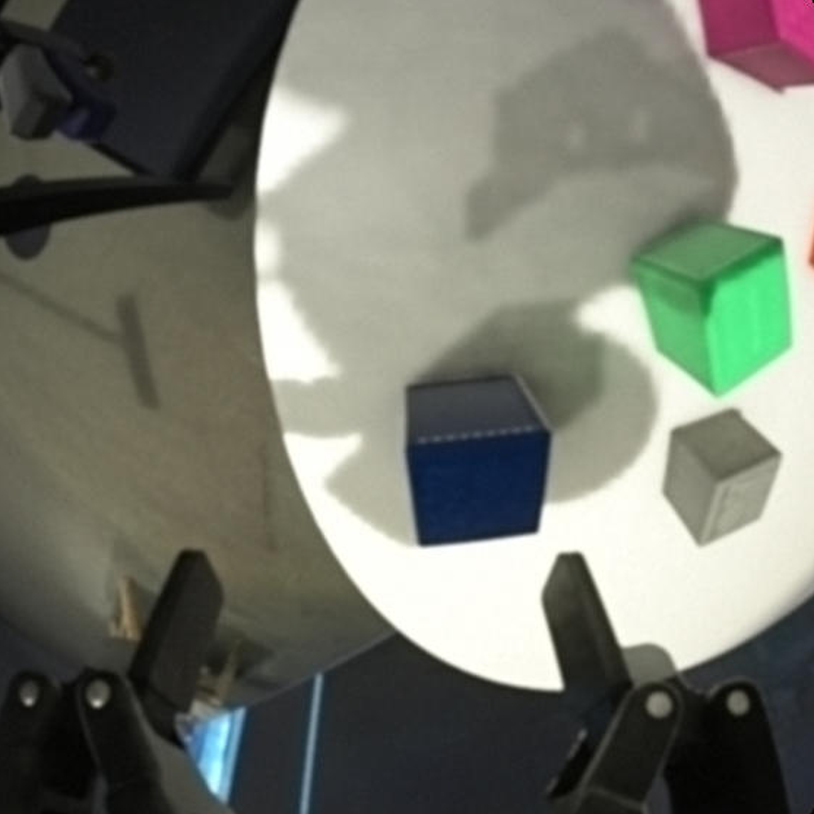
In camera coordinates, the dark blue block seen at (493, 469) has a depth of 5.5 inches.
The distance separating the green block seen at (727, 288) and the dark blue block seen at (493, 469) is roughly 4.3 inches.
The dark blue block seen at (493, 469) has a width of 2.0 inches.
